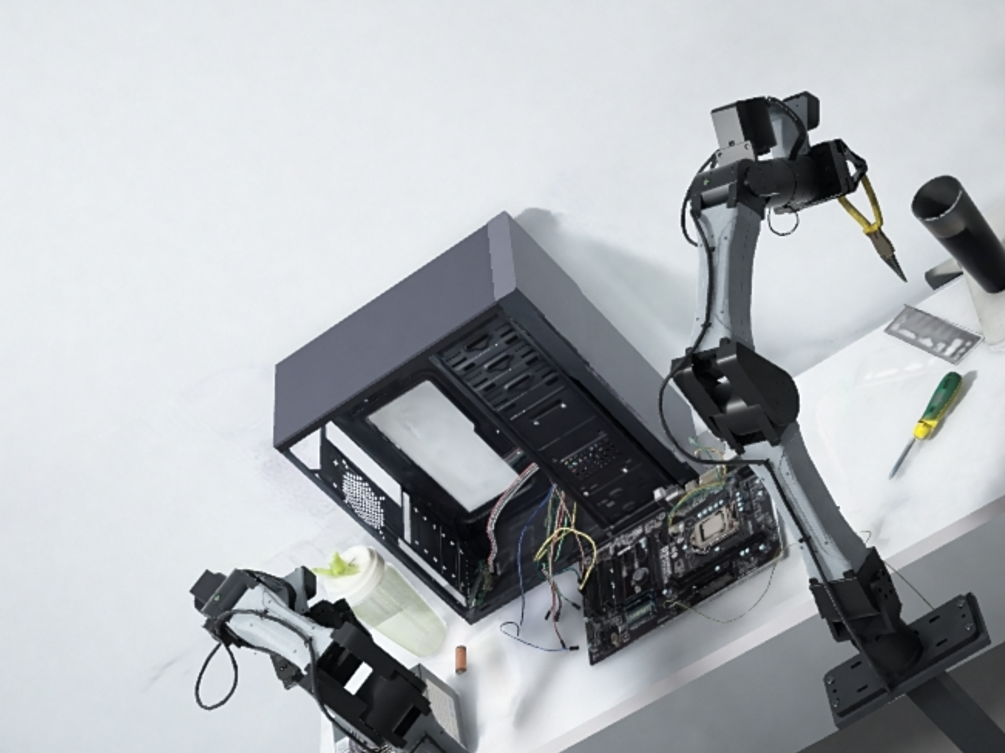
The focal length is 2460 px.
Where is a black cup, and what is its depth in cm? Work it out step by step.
Location: (991, 273)
Edge pixels: (947, 251), (984, 219)
Apparent size = √((984 - 947)² + (251 - 219)²) = 49 px
Physical size ≈ 6.1 cm
Depth = focal length · physical size / apparent size = 2460 · 6.1 / 49 = 306.2 cm
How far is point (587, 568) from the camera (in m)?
3.369
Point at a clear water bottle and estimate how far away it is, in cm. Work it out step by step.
Location: (389, 601)
Edge pixels: (387, 637), (421, 596)
Apparent size = √((421 - 387)² + (637 - 596)²) = 53 px
Physical size ≈ 7.4 cm
Depth = focal length · physical size / apparent size = 2460 · 7.4 / 53 = 343.5 cm
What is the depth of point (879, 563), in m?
2.832
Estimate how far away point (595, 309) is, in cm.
333.4
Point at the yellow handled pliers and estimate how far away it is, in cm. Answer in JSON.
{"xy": [885, 249], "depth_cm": 302.1}
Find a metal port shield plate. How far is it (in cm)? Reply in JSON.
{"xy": [933, 323], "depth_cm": 324.2}
